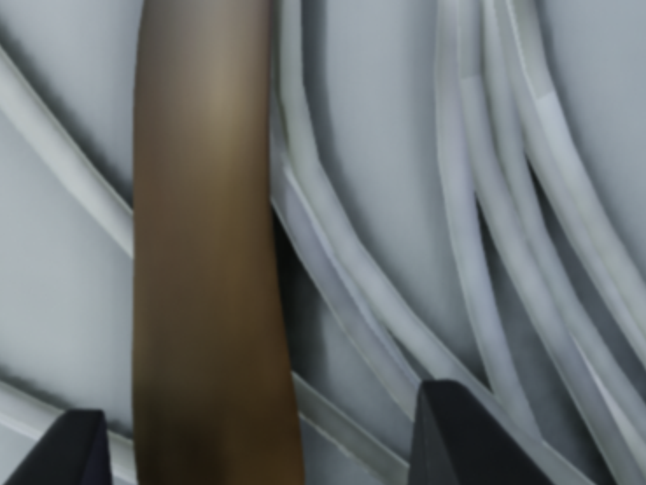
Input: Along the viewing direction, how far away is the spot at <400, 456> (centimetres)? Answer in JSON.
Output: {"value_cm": 10.3}
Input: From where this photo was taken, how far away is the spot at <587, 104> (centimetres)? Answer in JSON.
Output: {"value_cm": 8.5}
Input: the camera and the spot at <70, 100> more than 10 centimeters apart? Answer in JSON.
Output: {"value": false}
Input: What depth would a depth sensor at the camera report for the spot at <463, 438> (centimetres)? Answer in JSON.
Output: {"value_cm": 7.3}
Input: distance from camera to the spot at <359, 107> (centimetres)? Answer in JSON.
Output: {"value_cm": 8.5}
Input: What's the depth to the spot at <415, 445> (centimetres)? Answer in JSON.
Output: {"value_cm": 8.6}
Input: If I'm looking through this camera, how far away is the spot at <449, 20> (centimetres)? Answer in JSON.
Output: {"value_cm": 7.8}
